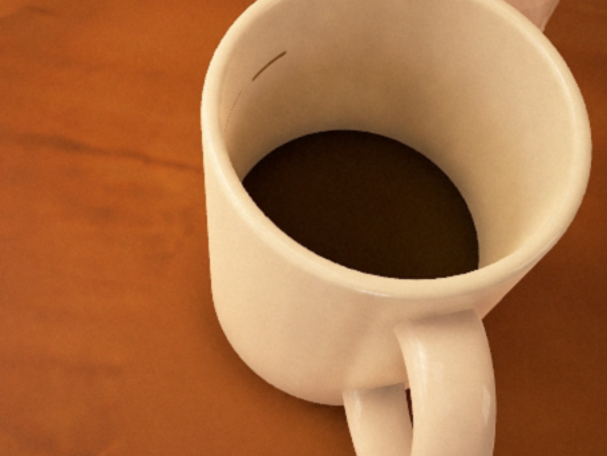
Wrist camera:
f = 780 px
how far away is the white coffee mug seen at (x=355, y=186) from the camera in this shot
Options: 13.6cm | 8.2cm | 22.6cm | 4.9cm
22.6cm
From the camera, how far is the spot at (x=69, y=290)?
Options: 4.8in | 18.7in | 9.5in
9.5in
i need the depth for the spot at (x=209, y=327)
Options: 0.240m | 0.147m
0.240m
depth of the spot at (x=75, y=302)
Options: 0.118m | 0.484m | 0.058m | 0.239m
0.239m
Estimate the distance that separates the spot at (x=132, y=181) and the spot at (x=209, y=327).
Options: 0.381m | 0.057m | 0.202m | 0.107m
0.057m
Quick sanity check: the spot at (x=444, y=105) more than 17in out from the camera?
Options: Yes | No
No
